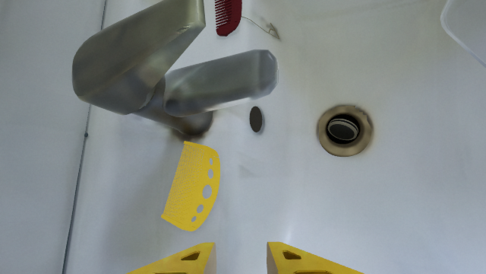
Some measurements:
<question>How far from the camera would you say the dark red comb at pixel (228, 27) is?</question>
<answer>Roughly 259 millimeters</answer>
<question>How far from the camera would you say the brass sink drain at pixel (355, 146) is?</question>
<answer>Roughly 307 millimeters</answer>
<question>How far from the camera would you say the yellow comb at pixel (202, 180) is?</question>
<answer>Roughly 242 millimeters</answer>
